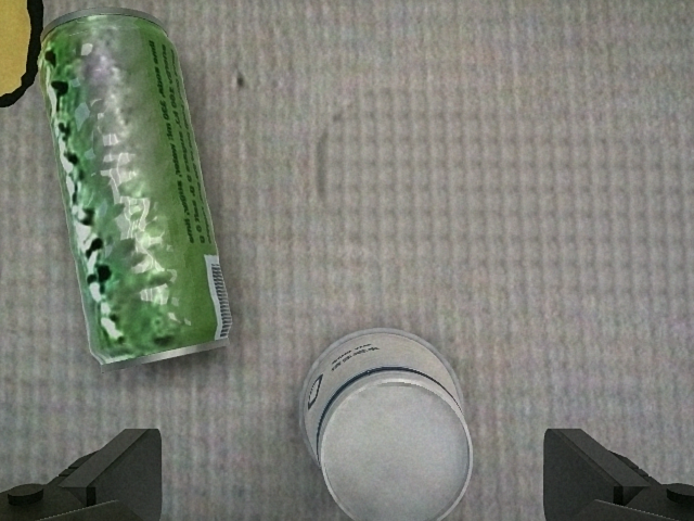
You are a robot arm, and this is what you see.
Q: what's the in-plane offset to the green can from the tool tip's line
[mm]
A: 88 left, then 68 up
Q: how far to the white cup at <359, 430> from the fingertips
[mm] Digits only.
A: 67
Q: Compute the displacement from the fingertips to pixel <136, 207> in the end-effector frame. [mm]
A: 81 left, then 64 up, then 96 forward
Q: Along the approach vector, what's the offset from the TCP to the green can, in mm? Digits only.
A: 96
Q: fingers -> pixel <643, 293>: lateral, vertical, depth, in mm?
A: 134 right, then 28 up, then 145 forward
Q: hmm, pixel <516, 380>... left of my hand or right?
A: right
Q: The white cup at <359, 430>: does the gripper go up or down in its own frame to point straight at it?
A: down
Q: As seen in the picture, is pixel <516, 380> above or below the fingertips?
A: above
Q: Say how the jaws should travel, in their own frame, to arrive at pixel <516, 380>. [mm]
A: 76 right, then 11 down, then 142 forward
